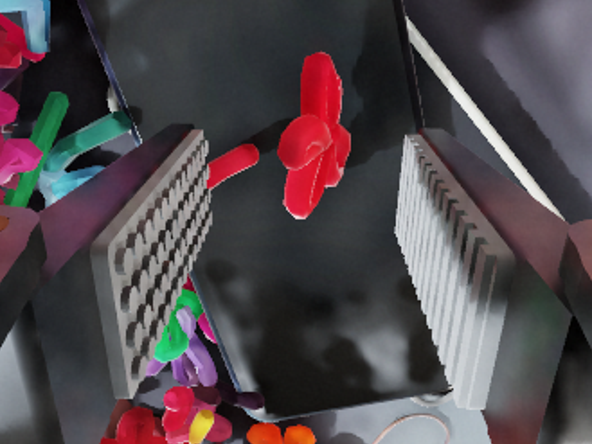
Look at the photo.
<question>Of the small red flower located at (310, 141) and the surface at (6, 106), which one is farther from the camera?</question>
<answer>The surface at (6, 106).</answer>
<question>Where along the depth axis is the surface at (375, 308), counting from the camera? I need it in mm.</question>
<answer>167 millimetres.</answer>
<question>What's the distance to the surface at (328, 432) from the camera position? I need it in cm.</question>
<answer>22 centimetres.</answer>
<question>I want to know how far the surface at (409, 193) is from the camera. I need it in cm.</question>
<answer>10 centimetres.</answer>
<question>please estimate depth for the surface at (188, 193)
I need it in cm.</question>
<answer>9 centimetres.</answer>
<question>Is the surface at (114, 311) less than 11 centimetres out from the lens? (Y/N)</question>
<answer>Y.</answer>
